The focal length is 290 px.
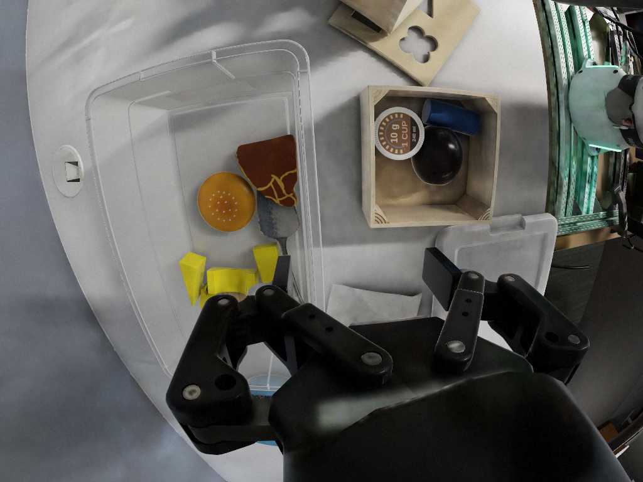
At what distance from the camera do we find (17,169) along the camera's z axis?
0.822 ft

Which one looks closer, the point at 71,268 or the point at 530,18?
the point at 530,18

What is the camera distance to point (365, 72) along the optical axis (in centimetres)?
26.5

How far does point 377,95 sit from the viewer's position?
22.1 cm

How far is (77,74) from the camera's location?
24.8 cm

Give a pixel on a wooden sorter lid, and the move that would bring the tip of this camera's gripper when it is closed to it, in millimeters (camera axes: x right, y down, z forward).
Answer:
(453, 28), offset (125, -247, 59)

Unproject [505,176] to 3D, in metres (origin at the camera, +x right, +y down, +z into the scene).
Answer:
(0.230, -0.082, 0.304)

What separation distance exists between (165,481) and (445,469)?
30.43 inches

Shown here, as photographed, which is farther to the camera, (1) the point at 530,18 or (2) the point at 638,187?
(2) the point at 638,187

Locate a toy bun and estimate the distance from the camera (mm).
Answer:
(233, 206), 304 mm

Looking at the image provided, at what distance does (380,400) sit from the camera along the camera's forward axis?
0.216ft

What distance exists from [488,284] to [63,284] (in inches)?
22.17

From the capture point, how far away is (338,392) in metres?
0.070

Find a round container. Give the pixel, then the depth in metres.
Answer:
(405, 141), 0.249 metres

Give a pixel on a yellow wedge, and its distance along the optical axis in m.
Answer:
(193, 282), 0.329 m

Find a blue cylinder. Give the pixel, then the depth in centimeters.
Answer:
(451, 120), 25.4 centimeters

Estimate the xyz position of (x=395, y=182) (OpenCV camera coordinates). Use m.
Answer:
(0.082, -0.065, 0.308)

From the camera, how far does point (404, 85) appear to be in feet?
0.883

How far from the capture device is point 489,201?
258 mm

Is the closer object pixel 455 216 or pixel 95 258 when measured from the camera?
pixel 455 216

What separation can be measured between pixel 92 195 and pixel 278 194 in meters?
0.285

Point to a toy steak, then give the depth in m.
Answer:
(272, 159), 0.288 m

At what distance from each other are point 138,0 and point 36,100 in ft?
0.783
